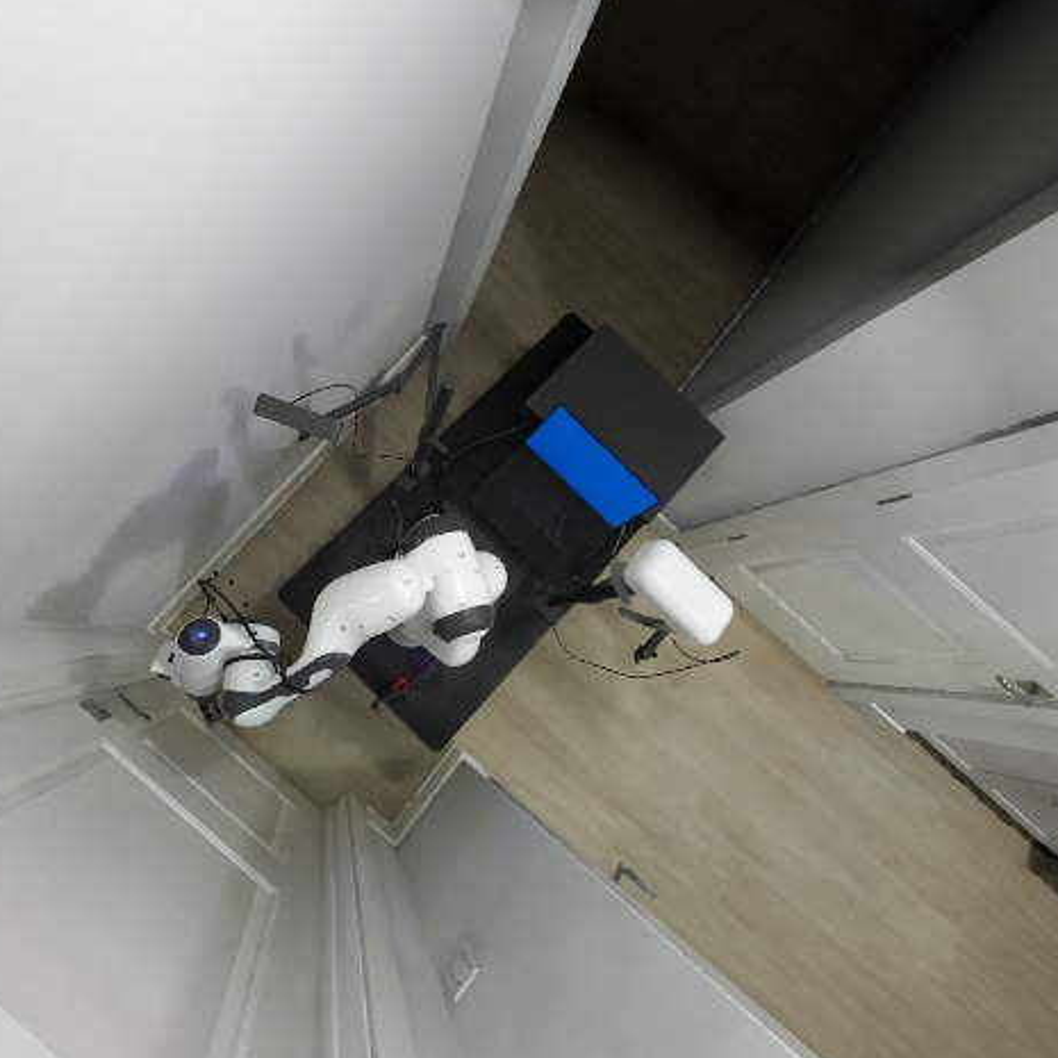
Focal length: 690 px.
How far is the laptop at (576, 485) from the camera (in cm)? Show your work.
Real size ≈ 37.5 cm
Endpoints: (514, 549), (611, 451)
Apparent size = sqrt((611 - 514)^2 + (549 - 451)^2) = 138 px
Distance from the camera = focal length * real size / apparent size = 690 * 37.5 / 138 = 187.5 cm
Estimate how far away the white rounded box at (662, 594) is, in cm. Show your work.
Real size ≈ 20.7 cm
Endpoints: (622, 557), (715, 641)
Apparent size = sqrt((715 - 622)^2 + (641 - 557)^2) = 125 px
Distance from the camera = focal length * real size / apparent size = 690 * 20.7 / 125 = 114.3 cm
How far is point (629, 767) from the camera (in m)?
2.658
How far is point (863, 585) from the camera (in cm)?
216.2
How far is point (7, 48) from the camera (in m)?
0.553
